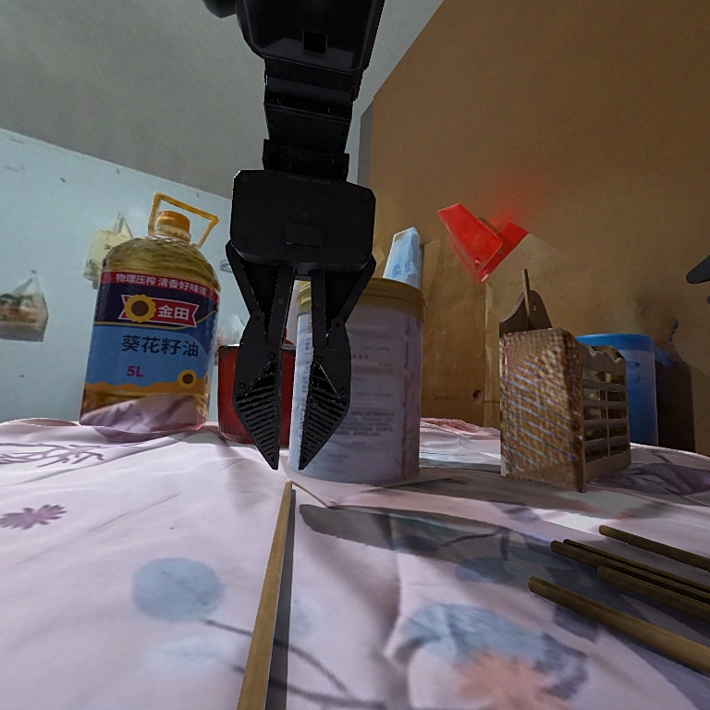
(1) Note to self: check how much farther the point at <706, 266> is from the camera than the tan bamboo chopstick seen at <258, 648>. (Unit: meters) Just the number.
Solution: 0.235
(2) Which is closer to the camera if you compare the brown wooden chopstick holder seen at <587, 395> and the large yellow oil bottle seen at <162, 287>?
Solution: brown wooden chopstick holder
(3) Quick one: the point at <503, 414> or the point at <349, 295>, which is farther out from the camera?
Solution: point at <503, 414>
